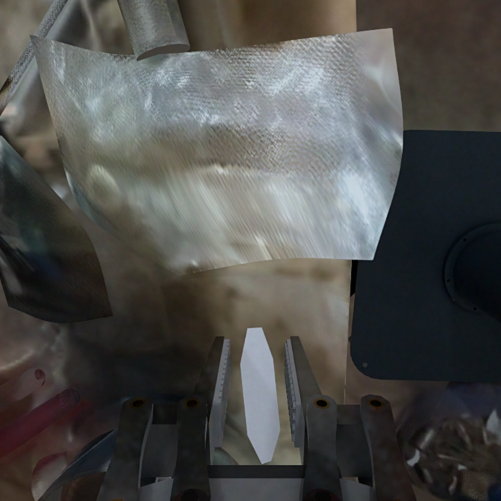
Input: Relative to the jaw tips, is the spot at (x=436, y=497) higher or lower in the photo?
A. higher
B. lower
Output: B
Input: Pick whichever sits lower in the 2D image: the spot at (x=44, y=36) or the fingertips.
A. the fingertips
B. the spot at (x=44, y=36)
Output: A
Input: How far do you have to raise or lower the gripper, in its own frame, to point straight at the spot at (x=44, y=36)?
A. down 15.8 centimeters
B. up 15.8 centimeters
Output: B
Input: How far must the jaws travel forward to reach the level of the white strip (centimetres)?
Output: 1.1 centimeters.
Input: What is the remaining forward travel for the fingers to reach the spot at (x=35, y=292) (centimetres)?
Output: 0.7 centimeters.
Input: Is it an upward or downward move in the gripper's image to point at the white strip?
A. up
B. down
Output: B
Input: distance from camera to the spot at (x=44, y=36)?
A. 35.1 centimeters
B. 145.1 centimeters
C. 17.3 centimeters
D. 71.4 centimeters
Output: C
